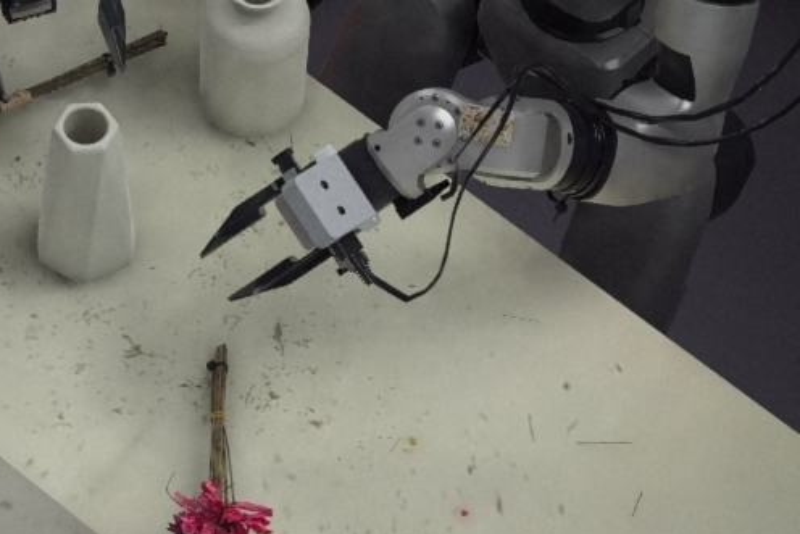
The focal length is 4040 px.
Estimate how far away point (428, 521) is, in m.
2.750
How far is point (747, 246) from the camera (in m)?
3.813
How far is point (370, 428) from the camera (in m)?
2.788
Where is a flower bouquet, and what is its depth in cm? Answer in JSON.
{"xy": [200, 526], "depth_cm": 269.0}
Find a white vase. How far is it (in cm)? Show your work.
Position in the image: (270, 79)
Edge pixels: (200, 68), (306, 68)
Size in the image = 306 - 200 = 106 px
True size ~ 7.6 cm
Distance = focal length * true size / size in the image = 4040 * 7.6 / 106 = 289.7 cm
